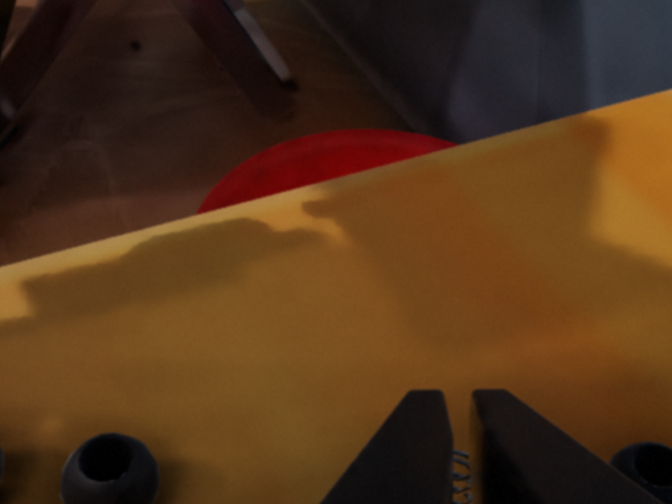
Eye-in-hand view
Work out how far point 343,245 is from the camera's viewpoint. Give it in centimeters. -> 24.0
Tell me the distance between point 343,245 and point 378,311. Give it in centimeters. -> 2.4
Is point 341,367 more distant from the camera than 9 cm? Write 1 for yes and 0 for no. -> 1
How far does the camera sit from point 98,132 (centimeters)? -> 109.1
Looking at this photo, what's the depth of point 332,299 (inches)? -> 8.9
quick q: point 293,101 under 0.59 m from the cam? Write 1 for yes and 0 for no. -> 0
